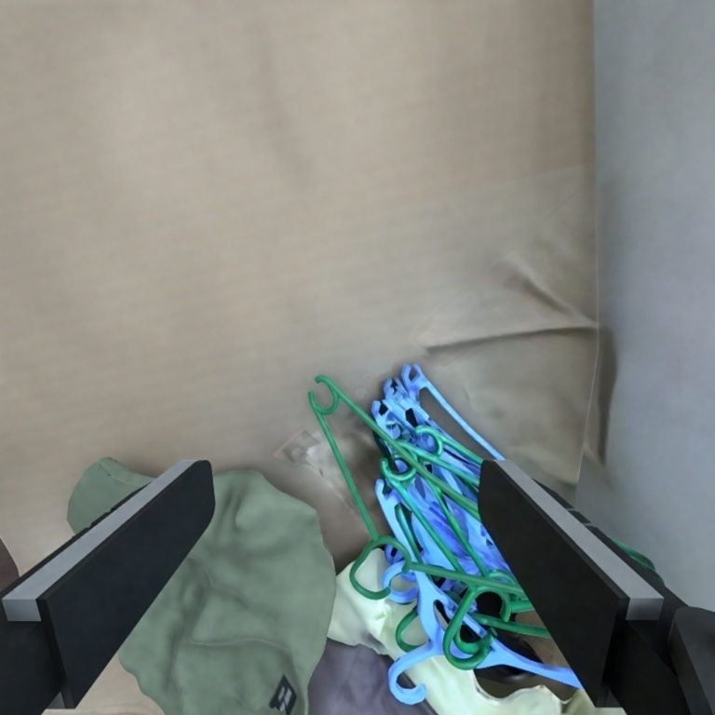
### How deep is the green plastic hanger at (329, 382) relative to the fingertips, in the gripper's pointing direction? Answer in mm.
166 mm

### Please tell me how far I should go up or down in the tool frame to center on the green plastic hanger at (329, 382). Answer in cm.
1.3 cm down

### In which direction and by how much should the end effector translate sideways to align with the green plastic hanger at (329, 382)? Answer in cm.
2.7 cm to the left

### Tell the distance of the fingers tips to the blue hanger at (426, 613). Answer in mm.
334 mm

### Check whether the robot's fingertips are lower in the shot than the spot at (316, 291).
yes

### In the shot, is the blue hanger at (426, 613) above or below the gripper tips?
below

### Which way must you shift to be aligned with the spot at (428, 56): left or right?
right

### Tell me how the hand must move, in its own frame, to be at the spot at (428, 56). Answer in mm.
75 mm to the right, 314 mm up, 198 mm forward

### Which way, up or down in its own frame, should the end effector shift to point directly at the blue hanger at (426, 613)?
down

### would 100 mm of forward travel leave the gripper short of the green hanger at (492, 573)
yes

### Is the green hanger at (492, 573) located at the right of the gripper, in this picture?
yes

